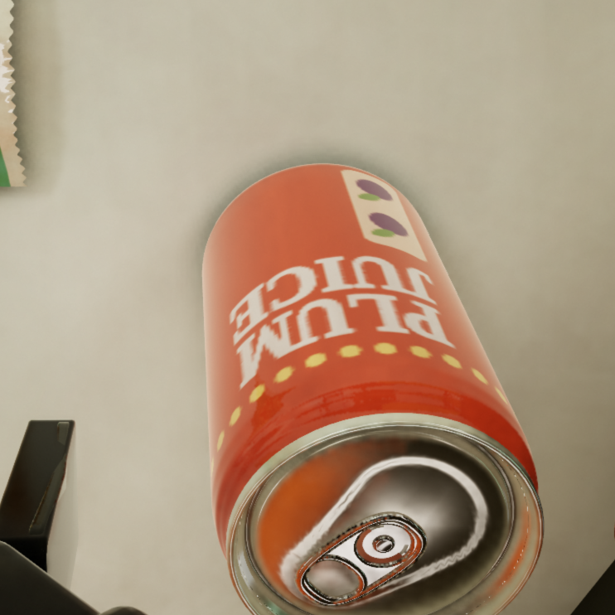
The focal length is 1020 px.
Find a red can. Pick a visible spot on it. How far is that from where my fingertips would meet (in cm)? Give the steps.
Where the fingertips would meet: at (337, 439), depth: about 17.2 cm
Red can: at (336, 431), depth: about 15.8 cm
Forward = object depth - fingertip depth = 15.8 - 17.2 = -1.4 cm
Right of the fingertips: about -0.2 cm
Down from the fingertips: about -0.3 cm
Total distance = sqrt(forward^2 + right^2 + down^2) = sqrt((-1.4)^2 + (-0.2)^2 + (-0.3)^2) = 1.4 cm
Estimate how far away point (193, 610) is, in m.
0.322
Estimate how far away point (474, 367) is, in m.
0.176
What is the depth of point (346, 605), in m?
0.180
